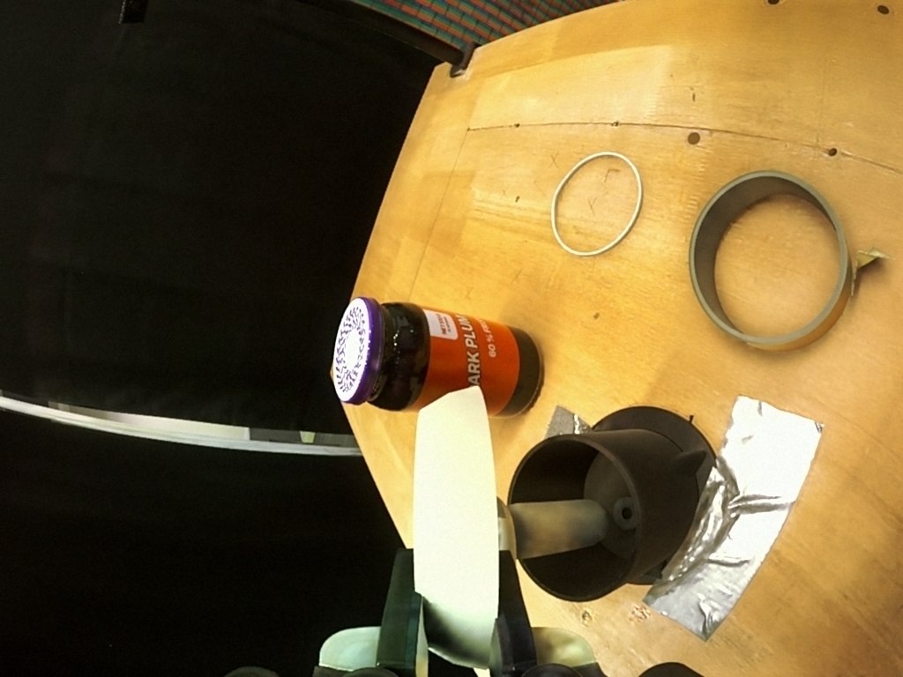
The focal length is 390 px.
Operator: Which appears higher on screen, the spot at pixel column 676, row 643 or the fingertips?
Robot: The fingertips.
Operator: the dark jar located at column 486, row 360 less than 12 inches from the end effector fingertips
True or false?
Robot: True.
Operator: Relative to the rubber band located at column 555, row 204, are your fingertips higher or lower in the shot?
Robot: Lower.
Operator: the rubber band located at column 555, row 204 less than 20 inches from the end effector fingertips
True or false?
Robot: True.
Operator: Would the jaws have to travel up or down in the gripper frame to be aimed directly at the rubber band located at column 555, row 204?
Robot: Up.
